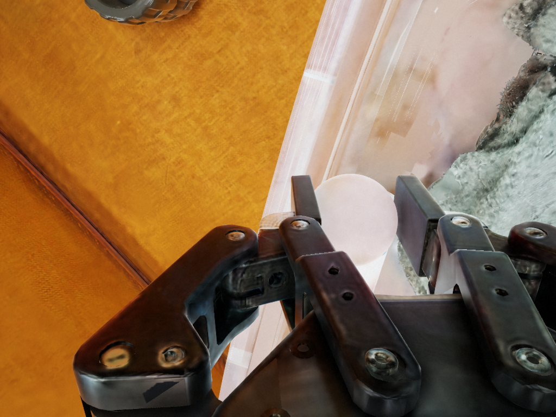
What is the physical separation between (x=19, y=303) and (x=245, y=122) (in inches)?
8.23

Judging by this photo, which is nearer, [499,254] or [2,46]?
[499,254]

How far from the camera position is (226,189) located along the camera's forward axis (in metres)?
0.37

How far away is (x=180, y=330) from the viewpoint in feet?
0.28

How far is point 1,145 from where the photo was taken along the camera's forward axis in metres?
0.37

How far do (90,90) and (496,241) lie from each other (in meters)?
0.33

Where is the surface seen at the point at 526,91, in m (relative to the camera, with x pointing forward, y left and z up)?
(0.269, -0.150, 0.071)

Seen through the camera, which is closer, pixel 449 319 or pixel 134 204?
pixel 449 319

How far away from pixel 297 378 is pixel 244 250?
42 mm

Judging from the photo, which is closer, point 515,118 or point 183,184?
point 515,118

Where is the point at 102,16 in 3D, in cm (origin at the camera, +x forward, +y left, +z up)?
(26.8, 10.6, 11.6)

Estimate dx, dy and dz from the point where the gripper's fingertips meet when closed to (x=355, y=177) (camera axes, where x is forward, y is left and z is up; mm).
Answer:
(-9, -1, 8)

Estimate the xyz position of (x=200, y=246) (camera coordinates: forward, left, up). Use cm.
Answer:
(11.4, 2.0, -1.0)

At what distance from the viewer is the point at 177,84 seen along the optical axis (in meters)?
0.34

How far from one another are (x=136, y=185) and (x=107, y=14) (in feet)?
0.52

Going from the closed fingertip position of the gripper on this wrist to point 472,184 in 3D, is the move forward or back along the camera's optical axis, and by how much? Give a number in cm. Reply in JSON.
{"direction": "forward", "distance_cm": 12.4}

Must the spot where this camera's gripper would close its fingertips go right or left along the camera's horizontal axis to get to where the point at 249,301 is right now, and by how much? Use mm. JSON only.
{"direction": "left", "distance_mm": 36}

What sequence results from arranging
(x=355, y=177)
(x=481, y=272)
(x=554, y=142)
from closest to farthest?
(x=481, y=272), (x=355, y=177), (x=554, y=142)

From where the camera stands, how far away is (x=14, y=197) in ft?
1.16

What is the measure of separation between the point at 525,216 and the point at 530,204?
0.01 meters

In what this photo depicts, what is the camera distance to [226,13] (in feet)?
1.03

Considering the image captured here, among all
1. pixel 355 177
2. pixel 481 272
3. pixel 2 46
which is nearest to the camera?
pixel 481 272

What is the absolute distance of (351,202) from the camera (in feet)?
0.50

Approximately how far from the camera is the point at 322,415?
7.2 centimetres

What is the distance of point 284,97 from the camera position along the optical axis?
0.33 m

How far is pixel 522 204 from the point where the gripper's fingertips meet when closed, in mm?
157

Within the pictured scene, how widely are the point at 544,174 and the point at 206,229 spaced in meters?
0.26
